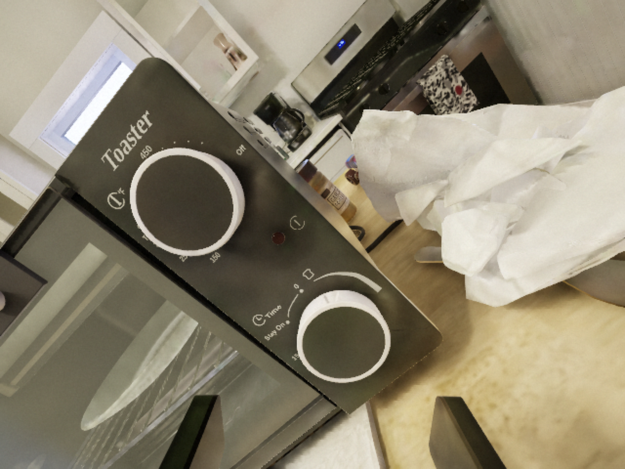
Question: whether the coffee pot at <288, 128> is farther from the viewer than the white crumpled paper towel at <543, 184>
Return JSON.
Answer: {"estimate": true}

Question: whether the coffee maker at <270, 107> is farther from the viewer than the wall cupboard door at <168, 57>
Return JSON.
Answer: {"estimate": true}

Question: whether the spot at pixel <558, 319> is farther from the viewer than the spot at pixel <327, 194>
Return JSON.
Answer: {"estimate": false}

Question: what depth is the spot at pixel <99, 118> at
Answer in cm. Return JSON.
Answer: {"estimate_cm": 11.6}

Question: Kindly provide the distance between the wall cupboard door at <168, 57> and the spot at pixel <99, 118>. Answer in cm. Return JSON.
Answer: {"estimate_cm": 139.4}

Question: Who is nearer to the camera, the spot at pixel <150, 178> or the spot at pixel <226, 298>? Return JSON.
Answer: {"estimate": "spot at pixel <150, 178>"}

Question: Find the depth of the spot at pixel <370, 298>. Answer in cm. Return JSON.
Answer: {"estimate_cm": 13.9}

